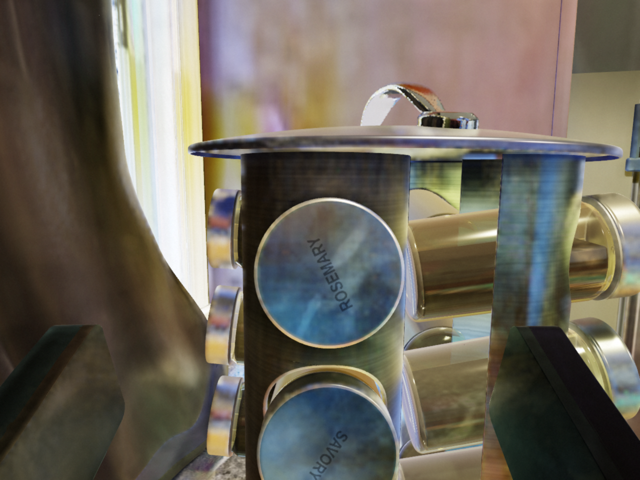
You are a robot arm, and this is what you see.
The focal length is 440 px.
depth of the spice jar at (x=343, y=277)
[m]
~0.129 m

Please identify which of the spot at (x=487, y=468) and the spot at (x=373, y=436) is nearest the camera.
the spot at (x=373, y=436)

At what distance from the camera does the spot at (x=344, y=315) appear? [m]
~0.129 m

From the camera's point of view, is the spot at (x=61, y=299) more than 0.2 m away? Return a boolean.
true

